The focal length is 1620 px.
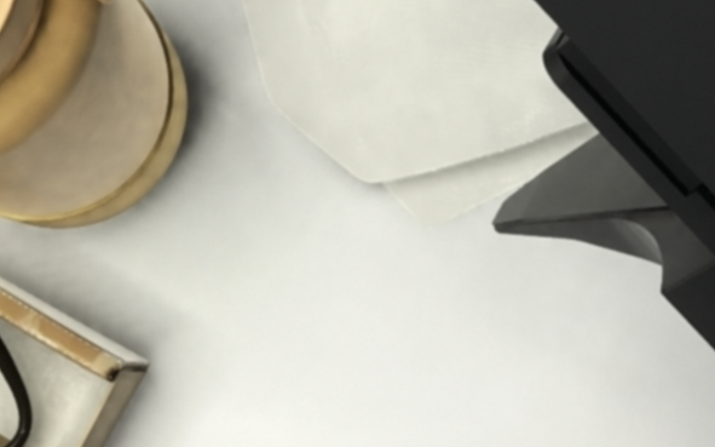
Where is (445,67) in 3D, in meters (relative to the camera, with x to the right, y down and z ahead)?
(0.033, -0.059, 0.607)

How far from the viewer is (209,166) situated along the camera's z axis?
0.61 m

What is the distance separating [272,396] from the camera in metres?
0.61

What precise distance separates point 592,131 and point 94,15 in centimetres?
24.7

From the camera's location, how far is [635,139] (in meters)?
0.23

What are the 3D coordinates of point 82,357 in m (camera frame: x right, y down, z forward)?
(-0.095, 0.046, 0.564)

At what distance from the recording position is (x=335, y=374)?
608 millimetres

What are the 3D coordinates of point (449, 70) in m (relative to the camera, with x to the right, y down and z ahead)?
(0.035, -0.057, 0.607)

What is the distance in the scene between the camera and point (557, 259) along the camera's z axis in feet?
2.00

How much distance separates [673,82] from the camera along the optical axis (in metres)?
0.18

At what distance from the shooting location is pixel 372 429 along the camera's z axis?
1.991 feet

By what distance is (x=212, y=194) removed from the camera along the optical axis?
0.61 metres

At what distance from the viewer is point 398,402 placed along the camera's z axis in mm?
607

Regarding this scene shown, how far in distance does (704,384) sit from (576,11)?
0.45 metres
